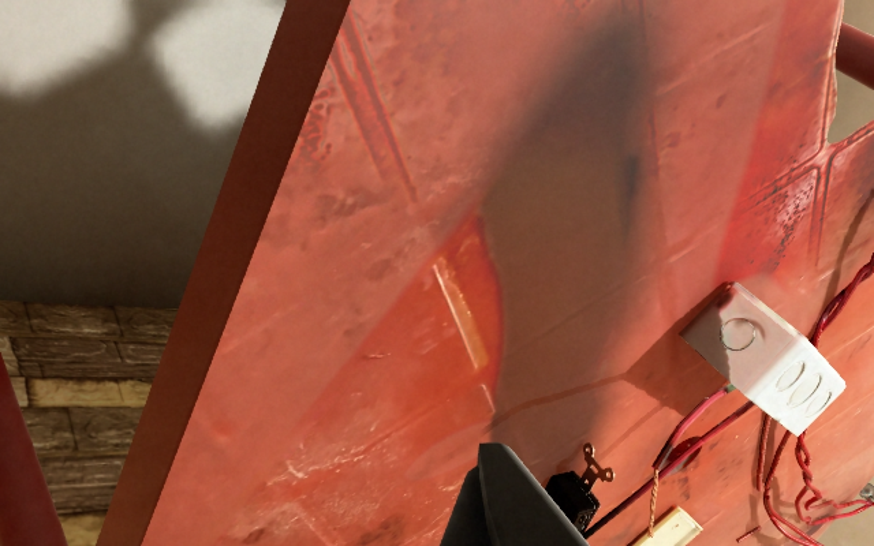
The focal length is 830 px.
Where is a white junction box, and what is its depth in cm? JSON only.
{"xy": [769, 341], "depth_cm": 47.2}
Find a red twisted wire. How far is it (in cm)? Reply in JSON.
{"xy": [867, 494], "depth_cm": 94.2}
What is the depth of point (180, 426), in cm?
35.7
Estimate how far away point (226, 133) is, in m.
1.117
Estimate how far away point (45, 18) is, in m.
0.925
